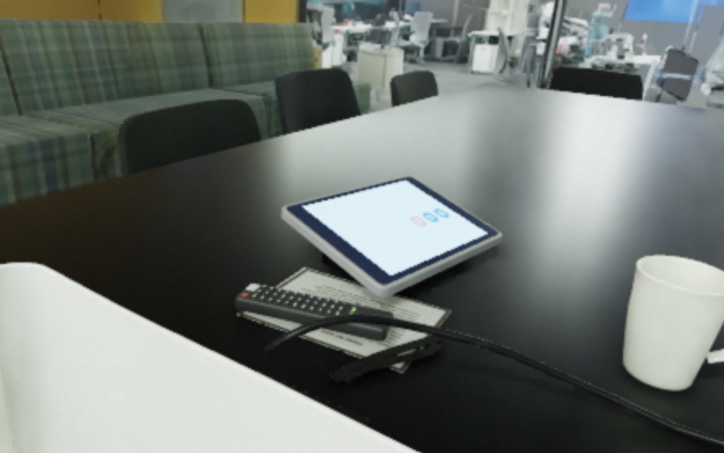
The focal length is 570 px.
What's the camera depth reading for the surface at 620,147?
About 160.7cm
At what distance from the camera does the black cable at 573,382 appear?
About 49.2cm
How far is the white tablet at 398,222 from where the picture was taken?
About 75.0cm
please estimate depth for the white cup at 692,295
About 49.1cm
